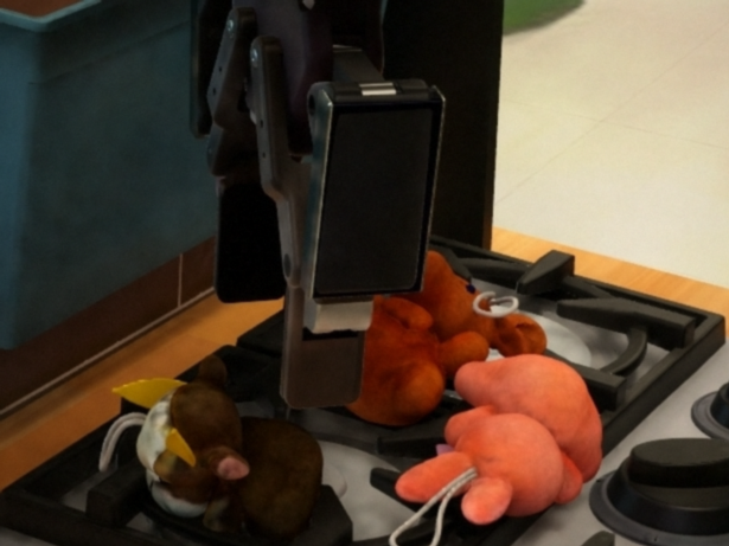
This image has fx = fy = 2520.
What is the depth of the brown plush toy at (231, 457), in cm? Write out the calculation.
Physical size ≈ 7.0 cm
Endpoints: (115, 388), (315, 507)
Apparent size = √((315 - 115)² + (507 - 388)²) = 233 px
Depth = focal length · physical size / apparent size = 2520 · 7.0 / 233 = 75.7 cm
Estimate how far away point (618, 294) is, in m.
0.967
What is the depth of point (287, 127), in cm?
68.4
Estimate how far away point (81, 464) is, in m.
0.802
